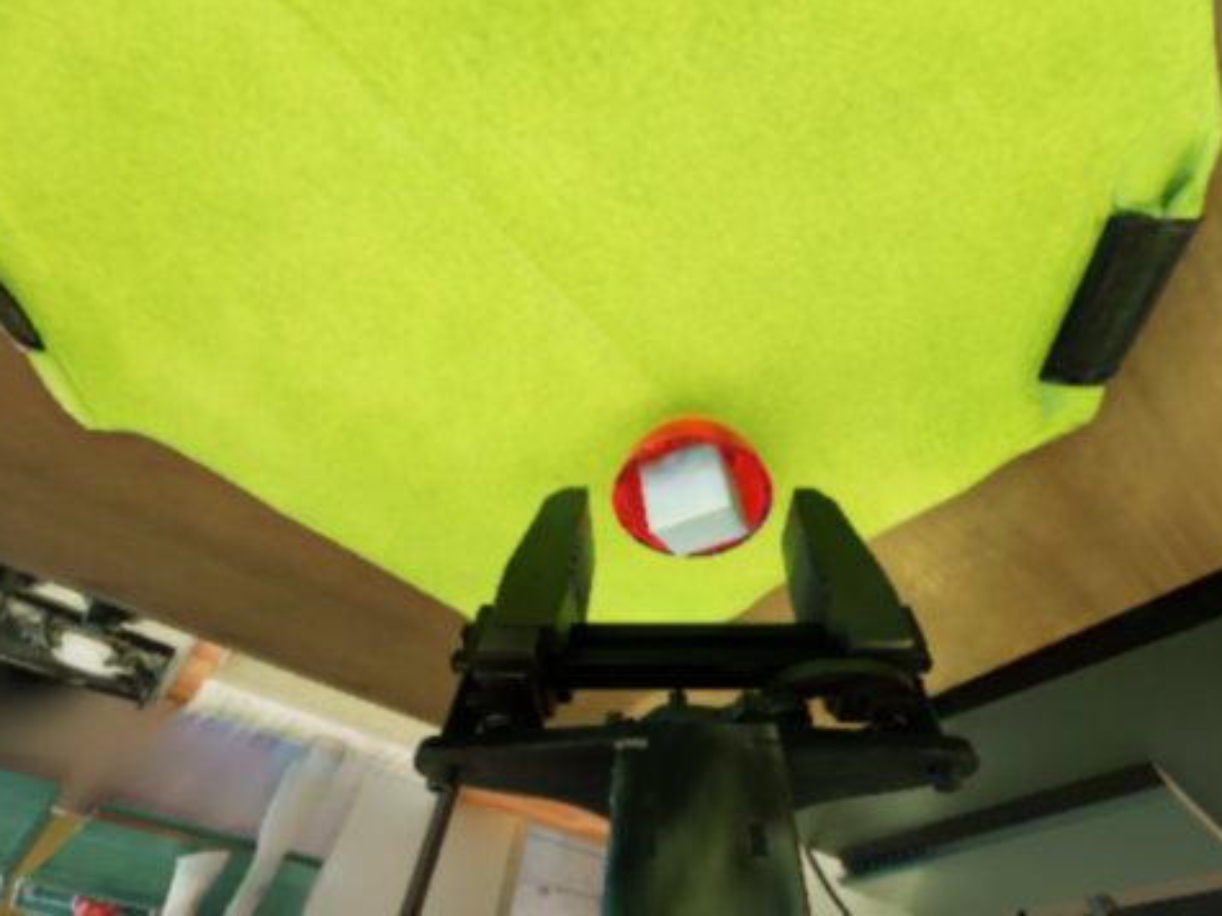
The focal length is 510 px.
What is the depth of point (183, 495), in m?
0.19
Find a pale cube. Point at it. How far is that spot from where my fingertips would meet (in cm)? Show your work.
Where the fingertips would meet: at (687, 520), depth ≈ 14.4 cm
Pale cube: at (683, 490), depth ≈ 14.4 cm
Ahead = object depth - fingertip depth = 14.4 - 14.4 = 0.0 cm
Right of the fingertips ≈ -0.1 cm
Down from the fingertips ≈ -0.8 cm
Total distance = sqrt(ahead^2 + right^2 + down^2) = sqrt(0.0^2 + (-0.1)^2 + (-0.8)^2) = 0.8 cm
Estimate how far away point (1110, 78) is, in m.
0.12
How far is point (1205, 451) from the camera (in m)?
0.18
